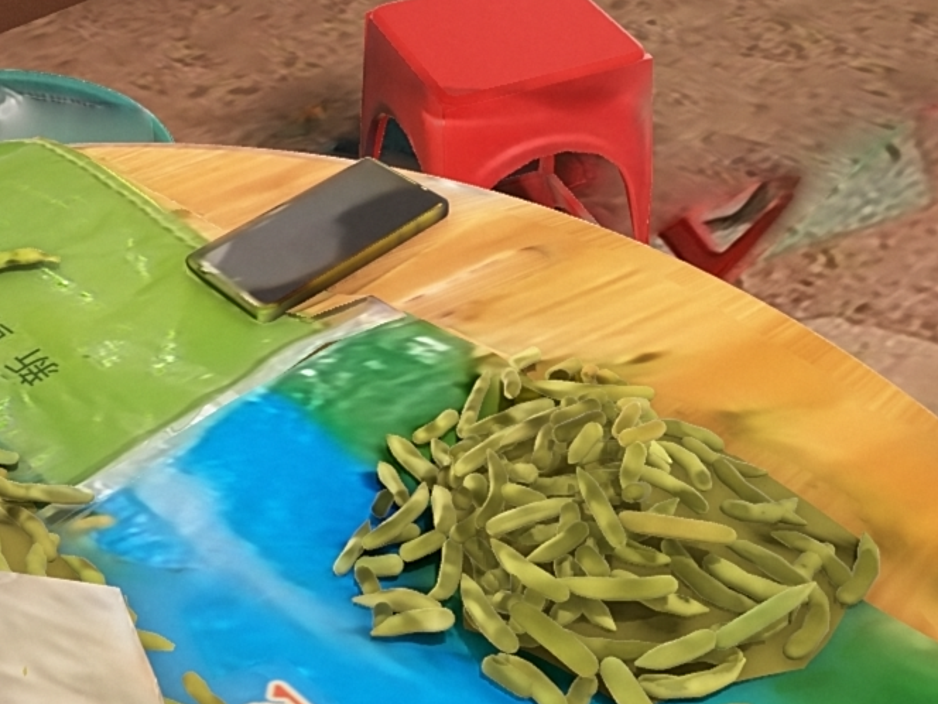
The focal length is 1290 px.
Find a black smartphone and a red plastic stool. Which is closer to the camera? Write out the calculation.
Black smartphone: at (300, 233), depth: about 80.6 cm
Red plastic stool: at (509, 77), depth: about 147.2 cm
Compare the depths: 80.6 < 147.2
Closer: black smartphone
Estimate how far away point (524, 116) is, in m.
1.486
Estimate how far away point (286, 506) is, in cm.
65.0
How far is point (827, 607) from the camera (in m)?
0.580
